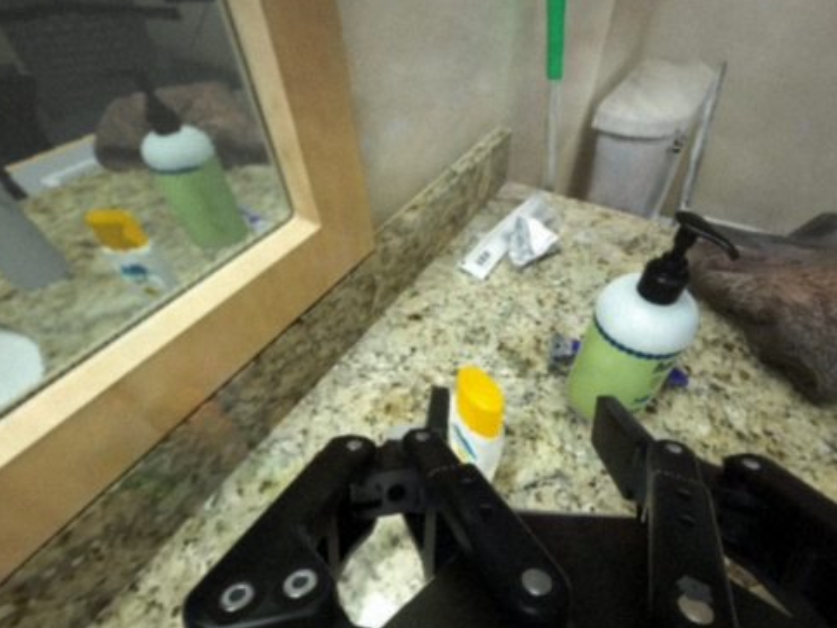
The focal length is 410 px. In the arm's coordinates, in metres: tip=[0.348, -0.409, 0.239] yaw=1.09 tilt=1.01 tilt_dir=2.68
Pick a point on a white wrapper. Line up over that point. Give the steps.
White wrapper: at (497, 239)
Where the gripper would land: (488, 529)
Error right in the picture ≈ 0.016 m
Error up in the picture ≈ 0.334 m
Picture right, in the arm's axes = (cos(yaw), sin(yaw)) = (cos(1.09), sin(1.09)) = (0.462, 0.887)
Picture up, in the arm's axes = (-sin(yaw), cos(yaw)) = (-0.887, 0.462)
Move = error right × picture right + error up × picture up = 0.016 × (0.462, 0.887) + 0.334 × (-0.887, 0.462) = (-0.289, 0.169) m
New position = tip + move = (0.348, -0.409) + (-0.289, 0.169) = (0.059, -0.240) m
Length of the move = √((-0.289)² + 0.169²) = 0.335 m
Already lined up (within 0.02 m)? 0.335 ≥ 0.02, so no
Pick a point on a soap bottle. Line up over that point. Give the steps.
Soap bottle: at (644, 331)
Where the gripper would land: (488, 529)
Error right in the picture ≈ 0.091 m
Error up in the picture ≈ 0.089 m
Picture right, in the arm's axes = (cos(yaw), sin(yaw)) = (cos(1.09), sin(1.09)) = (0.462, 0.887)
Picture up, in the arm's axes = (-sin(yaw), cos(yaw)) = (-0.887, 0.462)
Move = error right × picture right + error up × picture up = 0.091 × (0.462, 0.887) + 0.089 × (-0.887, 0.462) = (-0.037, 0.122) m
New position = tip + move = (0.348, -0.409) + (-0.037, 0.122) = (0.311, -0.287) m
Length of the move = √((-0.037)² + 0.122²) = 0.127 m
Already lined up (within 0.02 m)? 0.127 ≥ 0.02, so no
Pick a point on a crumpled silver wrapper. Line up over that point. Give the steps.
Crumpled silver wrapper: at (528, 249)
Where the gripper would land: (488, 529)
Error right in the picture ≈ 0.051 m
Error up in the picture ≈ 0.305 m
Picture right, in the arm's axes = (cos(yaw), sin(yaw)) = (cos(1.09), sin(1.09)) = (0.462, 0.887)
Picture up, in the arm's axes = (-sin(yaw), cos(yaw)) = (-0.887, 0.462)
Move = error right × picture right + error up × picture up = 0.051 × (0.462, 0.887) + 0.305 × (-0.887, 0.462) = (-0.247, 0.186) m
New position = tip + move = (0.348, -0.409) + (-0.247, 0.186) = (0.101, -0.223) m
Length of the move = √((-0.247)² + 0.186²) = 0.309 m
Already lined up (within 0.02 m)? 0.309 ≥ 0.02, so no
